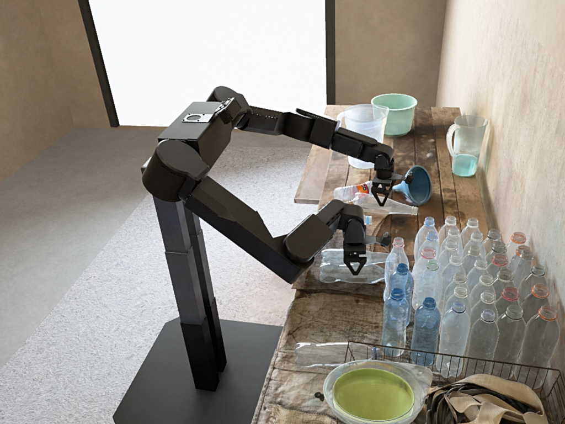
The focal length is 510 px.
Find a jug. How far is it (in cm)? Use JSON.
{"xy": [464, 138], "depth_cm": 201.3}
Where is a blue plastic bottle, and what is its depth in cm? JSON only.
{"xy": [426, 316], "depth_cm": 121.5}
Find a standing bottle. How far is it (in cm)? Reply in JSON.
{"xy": [548, 337], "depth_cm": 112.5}
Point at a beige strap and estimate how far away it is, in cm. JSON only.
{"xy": [486, 409], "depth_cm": 92.1}
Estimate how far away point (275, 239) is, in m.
1.238
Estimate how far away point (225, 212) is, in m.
1.224
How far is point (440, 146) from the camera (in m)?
2.351
